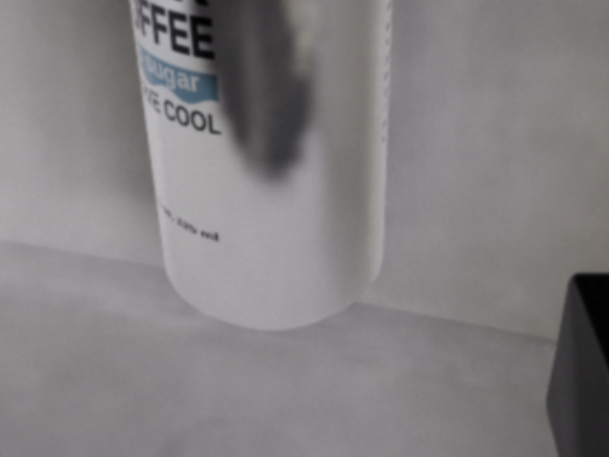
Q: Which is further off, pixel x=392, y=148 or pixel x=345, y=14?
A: Pixel x=392, y=148.
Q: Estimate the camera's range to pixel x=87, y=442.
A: 247 millimeters.
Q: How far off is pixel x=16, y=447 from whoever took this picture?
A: 243 millimeters.
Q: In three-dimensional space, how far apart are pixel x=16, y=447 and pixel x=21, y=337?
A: 41 millimeters.
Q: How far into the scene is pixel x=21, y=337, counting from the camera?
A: 274 millimeters.
